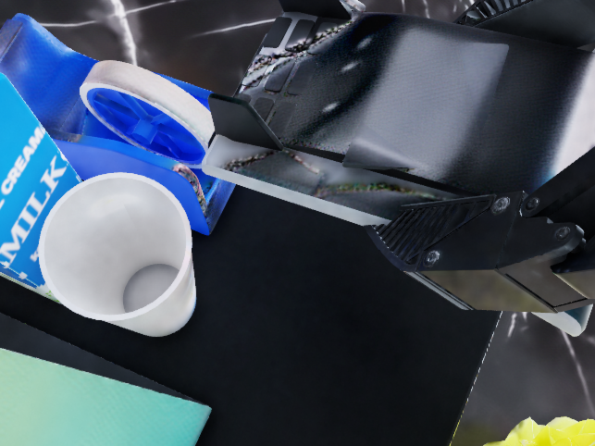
The cup near x=117, y=246 appears at a camera distance of 14 in.
The image puts the point at x=64, y=390 at a depth of 12 in.
From the viewpoint of this photo, the point at x=224, y=375 is 16 in away.
